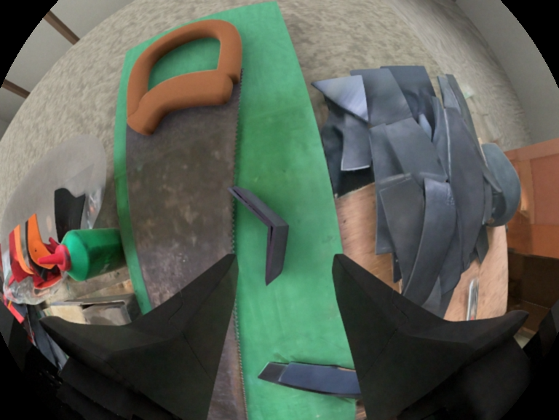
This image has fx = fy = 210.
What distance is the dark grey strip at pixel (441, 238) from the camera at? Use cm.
13.9 cm.

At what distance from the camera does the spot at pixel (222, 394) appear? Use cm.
17.6 cm.

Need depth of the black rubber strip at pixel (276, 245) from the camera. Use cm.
15.5 cm.

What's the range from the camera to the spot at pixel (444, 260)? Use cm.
14.5 cm.

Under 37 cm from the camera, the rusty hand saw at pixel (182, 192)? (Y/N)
Y.

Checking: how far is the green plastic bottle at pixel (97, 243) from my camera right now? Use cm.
15.4 cm.

